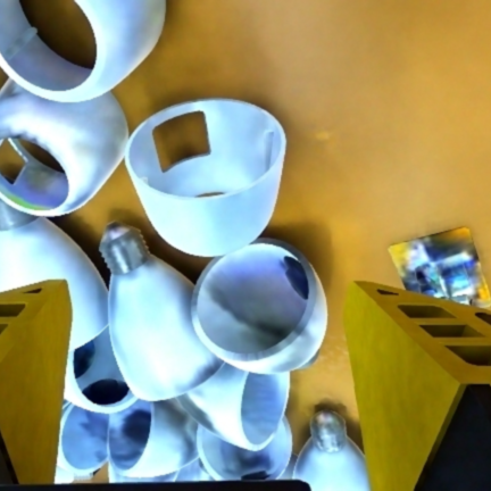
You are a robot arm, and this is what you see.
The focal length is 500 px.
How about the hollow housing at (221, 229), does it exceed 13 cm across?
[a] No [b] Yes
a
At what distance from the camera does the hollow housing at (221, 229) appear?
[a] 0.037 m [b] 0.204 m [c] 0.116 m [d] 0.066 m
b
